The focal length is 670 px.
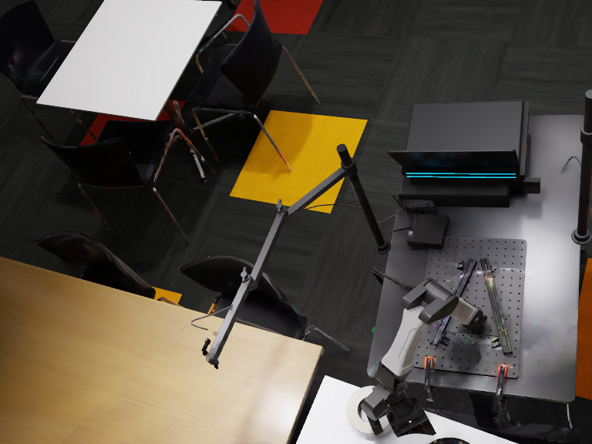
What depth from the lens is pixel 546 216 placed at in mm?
2161

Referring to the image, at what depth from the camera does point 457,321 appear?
6.727 ft

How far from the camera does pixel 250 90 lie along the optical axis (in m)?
3.25

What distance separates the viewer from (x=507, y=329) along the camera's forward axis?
199.1cm

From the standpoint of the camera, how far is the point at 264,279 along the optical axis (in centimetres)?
246.2

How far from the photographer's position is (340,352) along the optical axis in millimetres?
3002

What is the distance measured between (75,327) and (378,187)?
1618 millimetres

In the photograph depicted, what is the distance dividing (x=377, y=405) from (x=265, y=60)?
1971 mm

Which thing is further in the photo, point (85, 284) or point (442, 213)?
point (85, 284)

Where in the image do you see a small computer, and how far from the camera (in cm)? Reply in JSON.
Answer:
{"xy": [427, 234], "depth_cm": 220.7}

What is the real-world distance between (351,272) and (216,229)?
2.673 ft

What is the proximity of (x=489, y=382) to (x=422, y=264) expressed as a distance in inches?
17.43

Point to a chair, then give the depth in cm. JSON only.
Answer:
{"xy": [122, 167], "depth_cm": 314.8}

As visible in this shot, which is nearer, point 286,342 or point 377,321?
point 377,321

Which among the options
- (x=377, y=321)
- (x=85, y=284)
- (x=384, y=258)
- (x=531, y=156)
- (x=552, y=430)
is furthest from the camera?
(x=384, y=258)

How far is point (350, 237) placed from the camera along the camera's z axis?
3303mm

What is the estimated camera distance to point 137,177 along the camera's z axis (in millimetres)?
3215

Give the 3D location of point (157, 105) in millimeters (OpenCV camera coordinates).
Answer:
(-644, -544, 3127)

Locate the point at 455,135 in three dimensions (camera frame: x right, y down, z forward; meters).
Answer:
(0.531, -0.288, 2.230)

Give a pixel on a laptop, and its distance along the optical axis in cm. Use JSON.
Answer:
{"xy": [489, 136], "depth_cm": 218.6}
